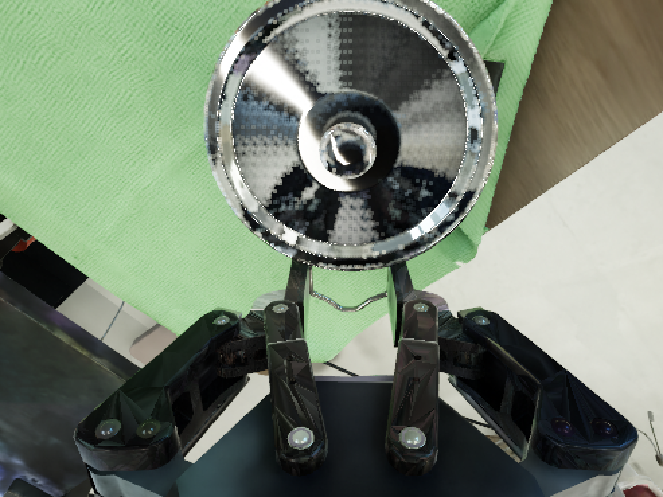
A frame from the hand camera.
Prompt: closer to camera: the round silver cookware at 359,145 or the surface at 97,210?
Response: round silver cookware at 359,145

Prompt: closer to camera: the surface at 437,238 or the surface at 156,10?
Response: surface at 437,238

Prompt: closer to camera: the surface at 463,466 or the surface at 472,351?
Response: surface at 463,466

